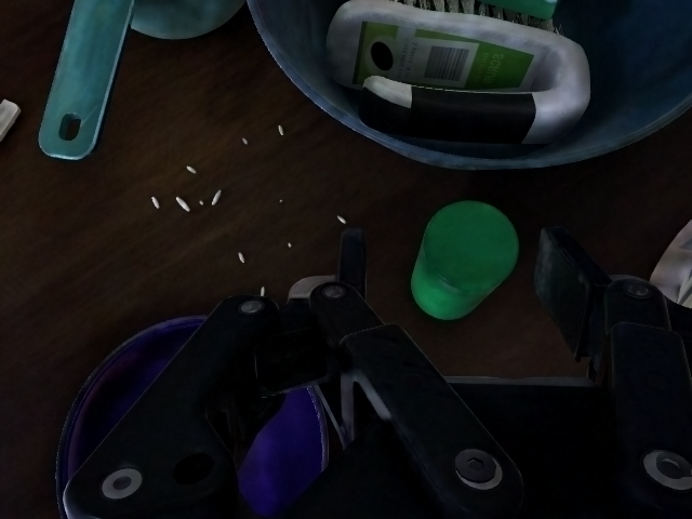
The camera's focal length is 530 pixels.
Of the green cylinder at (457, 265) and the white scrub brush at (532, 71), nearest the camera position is the green cylinder.
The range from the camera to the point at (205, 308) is 8.7 in.
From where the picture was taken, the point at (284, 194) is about 9.2 in away.
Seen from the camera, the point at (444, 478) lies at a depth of 2.7 in.
